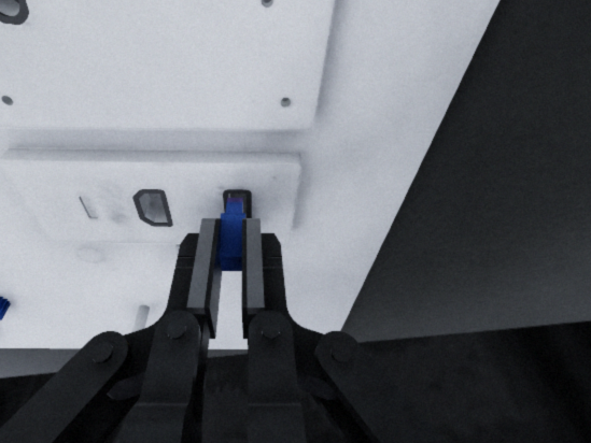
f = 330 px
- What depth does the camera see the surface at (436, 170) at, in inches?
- Its depth is about 6 inches.
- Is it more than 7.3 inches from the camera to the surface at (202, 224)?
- No.
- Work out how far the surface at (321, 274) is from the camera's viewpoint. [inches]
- About 8 inches.
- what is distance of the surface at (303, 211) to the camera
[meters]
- That's 0.16 meters.
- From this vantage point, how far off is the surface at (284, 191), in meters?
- 0.14 meters.
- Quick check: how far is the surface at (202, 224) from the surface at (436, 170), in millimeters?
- Approximately 107 millimeters.
